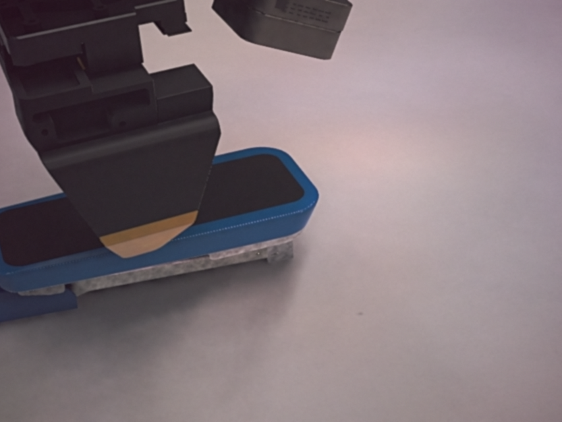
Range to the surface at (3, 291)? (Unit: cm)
40.0 cm

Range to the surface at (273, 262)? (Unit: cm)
44.5 cm

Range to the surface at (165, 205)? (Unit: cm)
34.5 cm

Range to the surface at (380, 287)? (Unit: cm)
43.0 cm

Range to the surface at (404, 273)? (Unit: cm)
43.9 cm

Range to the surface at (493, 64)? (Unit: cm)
63.2 cm

